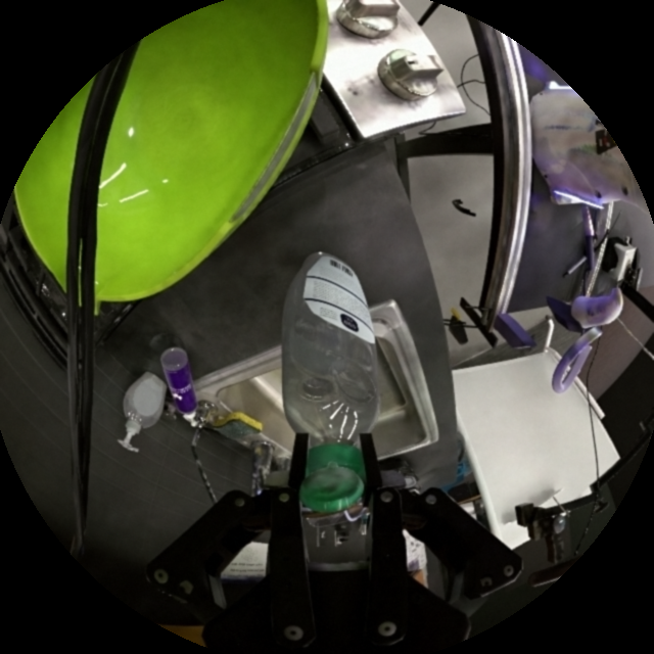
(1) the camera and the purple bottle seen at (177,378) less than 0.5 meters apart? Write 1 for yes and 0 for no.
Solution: 1
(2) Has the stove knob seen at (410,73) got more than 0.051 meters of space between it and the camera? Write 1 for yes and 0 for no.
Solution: 1
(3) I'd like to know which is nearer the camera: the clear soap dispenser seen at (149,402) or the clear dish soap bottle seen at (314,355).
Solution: The clear dish soap bottle
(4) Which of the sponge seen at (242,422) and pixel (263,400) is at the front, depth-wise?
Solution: The sponge seen at (242,422)
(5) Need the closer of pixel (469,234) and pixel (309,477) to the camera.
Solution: Pixel (309,477)
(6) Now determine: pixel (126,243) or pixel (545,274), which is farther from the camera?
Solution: Pixel (545,274)
